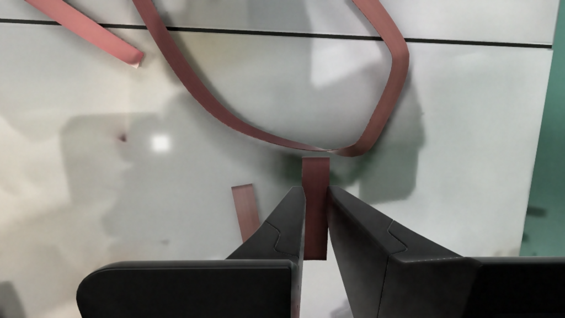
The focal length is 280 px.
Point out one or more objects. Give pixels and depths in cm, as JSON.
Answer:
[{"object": "long pinkish-red strip", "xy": [376, 14], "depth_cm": 15.2}]

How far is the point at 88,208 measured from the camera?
5.50 inches

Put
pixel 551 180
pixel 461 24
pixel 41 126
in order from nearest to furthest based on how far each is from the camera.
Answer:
pixel 41 126 → pixel 461 24 → pixel 551 180

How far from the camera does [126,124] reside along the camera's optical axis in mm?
138

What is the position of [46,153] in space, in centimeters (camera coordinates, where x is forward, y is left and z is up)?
(13.0, 11.0, 0.2)

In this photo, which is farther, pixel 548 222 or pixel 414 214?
pixel 548 222

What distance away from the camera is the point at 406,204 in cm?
19.8

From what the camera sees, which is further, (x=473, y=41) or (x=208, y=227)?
(x=473, y=41)

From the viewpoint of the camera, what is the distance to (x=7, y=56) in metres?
0.120

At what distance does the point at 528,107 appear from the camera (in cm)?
21.5

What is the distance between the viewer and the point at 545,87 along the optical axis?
0.709ft

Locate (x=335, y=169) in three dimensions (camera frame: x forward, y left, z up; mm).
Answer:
(176, -33, -7)

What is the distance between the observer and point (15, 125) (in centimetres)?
12.5

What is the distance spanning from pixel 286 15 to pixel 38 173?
14.5 cm

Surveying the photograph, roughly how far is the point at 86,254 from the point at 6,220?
0.038m

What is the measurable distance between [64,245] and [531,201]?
0.425 metres

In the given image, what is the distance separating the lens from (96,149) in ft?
0.446

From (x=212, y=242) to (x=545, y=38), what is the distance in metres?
0.276
